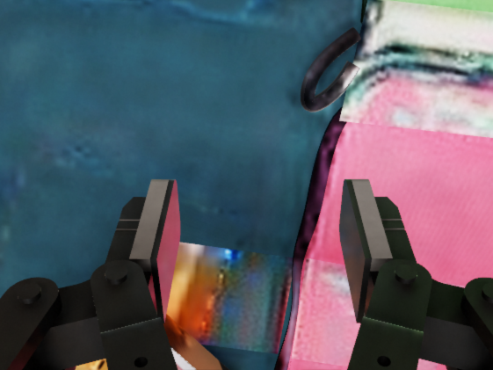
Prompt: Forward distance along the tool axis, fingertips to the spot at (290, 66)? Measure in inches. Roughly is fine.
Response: around 5 inches

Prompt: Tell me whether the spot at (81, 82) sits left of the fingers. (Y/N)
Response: Y

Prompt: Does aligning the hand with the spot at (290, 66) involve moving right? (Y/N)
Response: Y

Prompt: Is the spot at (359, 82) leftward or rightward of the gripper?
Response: right

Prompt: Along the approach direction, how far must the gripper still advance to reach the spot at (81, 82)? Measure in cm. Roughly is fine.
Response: around 13 centimeters

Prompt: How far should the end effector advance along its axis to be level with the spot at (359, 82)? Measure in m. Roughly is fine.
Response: around 0.12 meters

